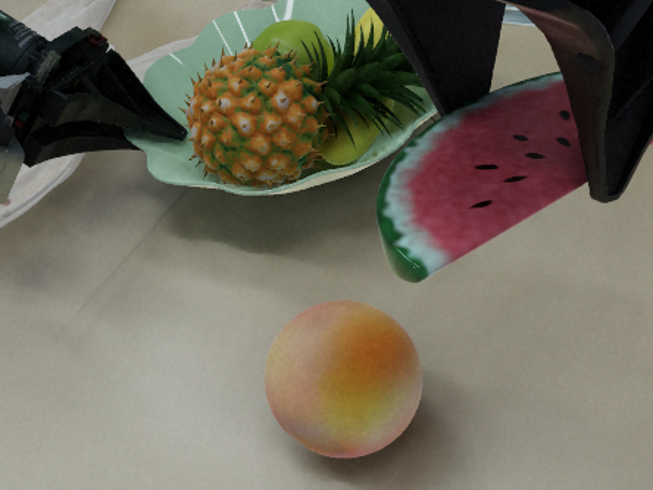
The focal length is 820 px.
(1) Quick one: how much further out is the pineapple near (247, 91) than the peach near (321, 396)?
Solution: 12.3 centimetres
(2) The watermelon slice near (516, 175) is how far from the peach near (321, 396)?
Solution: 14.6 centimetres
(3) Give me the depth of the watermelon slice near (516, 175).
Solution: 28.1 centimetres
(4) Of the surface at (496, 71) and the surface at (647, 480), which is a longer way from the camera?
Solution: The surface at (496, 71)
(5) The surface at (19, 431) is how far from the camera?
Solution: 47.3 centimetres
